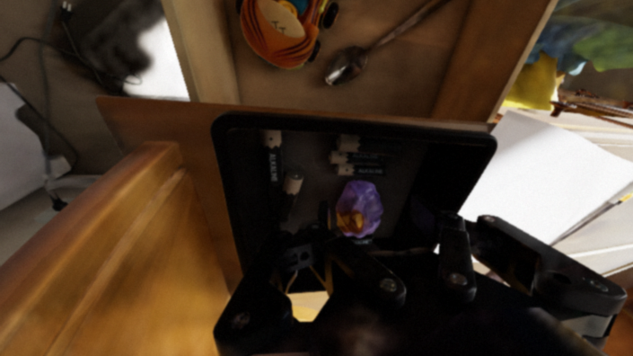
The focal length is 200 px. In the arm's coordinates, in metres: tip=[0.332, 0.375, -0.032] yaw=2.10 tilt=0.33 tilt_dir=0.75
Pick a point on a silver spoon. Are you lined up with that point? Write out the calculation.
Silver spoon: at (347, 65)
Going straight down, the gripper lands at: (362, 187)
Offset right in the picture ≈ 0.016 m (measured parallel to the ground, though from here the point appears left of the landing spot)
Offset up in the picture ≈ 0.085 m
Picture right, in the arm's axes = (cos(yaw), sin(yaw)) = (cos(2.10), sin(2.10)) = (-0.505, 0.863)
Picture up, in the arm's axes = (-sin(yaw), cos(yaw)) = (-0.863, -0.505)
Move = offset right × picture right + offset up × picture up = 0.016 × (-0.505, 0.863) + 0.085 × (-0.863, -0.505) = (-0.081, -0.029) m
Target = tip + move = (0.332, 0.375) + (-0.081, -0.029) = (0.251, 0.346) m
Length of the move = √((-0.081)² + (-0.029)²) = 0.086 m
Lined up (within 0.02 m)? 0.086 ≥ 0.02, so no
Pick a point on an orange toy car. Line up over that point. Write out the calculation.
Orange toy car: at (293, 32)
Going straight down, the gripper lands at: (362, 187)
Offset right in the picture ≈ -0.051 m
Offset up in the picture ≈ 0.123 m
Picture right, in the arm's axes = (cos(yaw), sin(yaw)) = (cos(2.10), sin(2.10)) = (-0.505, 0.863)
Picture up, in the arm's axes = (-sin(yaw), cos(yaw)) = (-0.863, -0.505)
Move = offset right × picture right + offset up × picture up = -0.051 × (-0.505, 0.863) + 0.123 × (-0.863, -0.505) = (-0.080, -0.106) m
Target = tip + move = (0.332, 0.375) + (-0.080, -0.106) = (0.252, 0.269) m
Length of the move = √((-0.080)² + (-0.106)²) = 0.133 m
Lined up before the move (within 0.02 m)? 0.133 ≥ 0.02, so no
